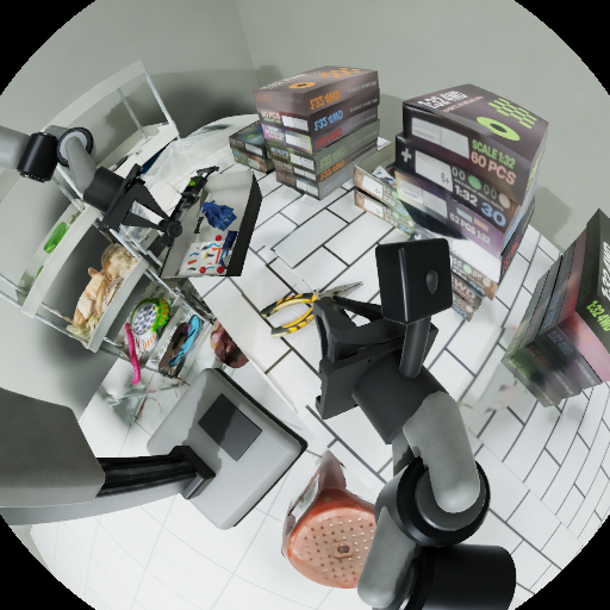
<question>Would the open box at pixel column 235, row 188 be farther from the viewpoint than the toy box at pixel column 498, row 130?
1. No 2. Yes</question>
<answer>2.</answer>
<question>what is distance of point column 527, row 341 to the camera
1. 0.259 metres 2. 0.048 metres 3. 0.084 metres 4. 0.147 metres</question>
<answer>1.</answer>
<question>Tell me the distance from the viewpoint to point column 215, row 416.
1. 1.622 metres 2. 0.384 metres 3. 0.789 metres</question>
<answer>3.</answer>
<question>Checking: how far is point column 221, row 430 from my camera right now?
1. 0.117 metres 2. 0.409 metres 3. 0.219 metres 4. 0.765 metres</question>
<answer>4.</answer>
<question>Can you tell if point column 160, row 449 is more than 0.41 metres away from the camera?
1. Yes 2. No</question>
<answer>1.</answer>
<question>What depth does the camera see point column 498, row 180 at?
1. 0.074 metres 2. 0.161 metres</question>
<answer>2.</answer>
